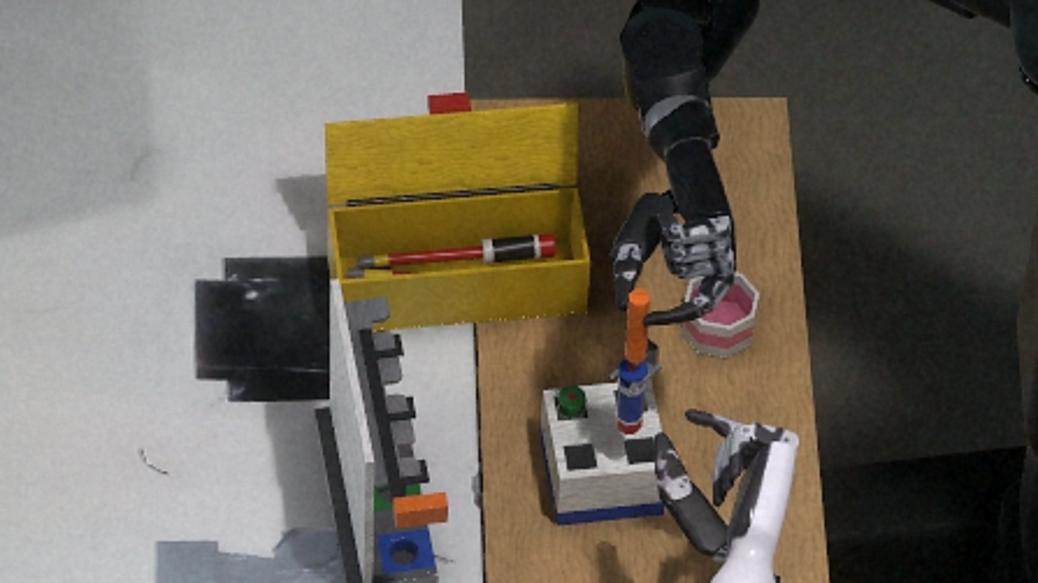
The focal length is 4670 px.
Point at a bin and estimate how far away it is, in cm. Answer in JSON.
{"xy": [447, 203], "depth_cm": 393.7}
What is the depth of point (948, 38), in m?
5.120
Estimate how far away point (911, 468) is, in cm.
409.4
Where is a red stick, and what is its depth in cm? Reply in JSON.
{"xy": [502, 254], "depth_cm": 396.9}
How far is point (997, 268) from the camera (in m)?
4.937
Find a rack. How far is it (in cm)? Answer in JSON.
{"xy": [372, 421], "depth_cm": 368.8}
